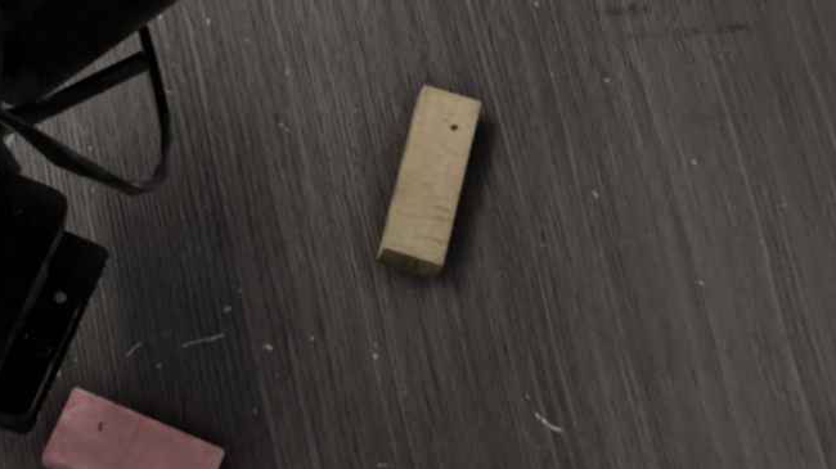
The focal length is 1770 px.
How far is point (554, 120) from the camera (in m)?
0.731
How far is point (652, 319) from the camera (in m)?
0.708
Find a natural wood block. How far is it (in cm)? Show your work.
Position in the image: (448, 161)
Opposite edges: (407, 270), (452, 92)
Size in the image = √((452 - 407)² + (270 - 92)²) = 184 px
True size ≈ 7.7 cm
Depth = focal length × true size / size in the image = 1770 × 7.7 / 184 = 74.1 cm
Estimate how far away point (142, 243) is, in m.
0.685
